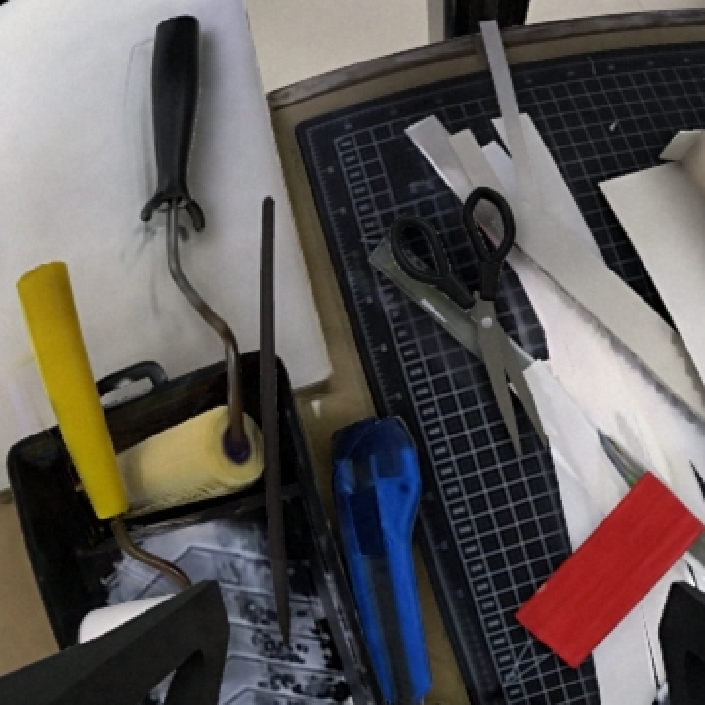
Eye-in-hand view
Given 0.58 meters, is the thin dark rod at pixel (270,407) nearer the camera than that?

yep

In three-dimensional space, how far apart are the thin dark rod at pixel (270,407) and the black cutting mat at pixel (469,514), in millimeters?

Straight line: 112 millimeters.

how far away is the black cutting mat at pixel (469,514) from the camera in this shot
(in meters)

About 0.275 meters.

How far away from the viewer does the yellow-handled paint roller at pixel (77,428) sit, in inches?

Approximately 9.4 inches.

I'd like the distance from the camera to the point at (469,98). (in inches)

Roughly 12.1 inches.

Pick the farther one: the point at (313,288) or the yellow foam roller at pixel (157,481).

That would be the point at (313,288).

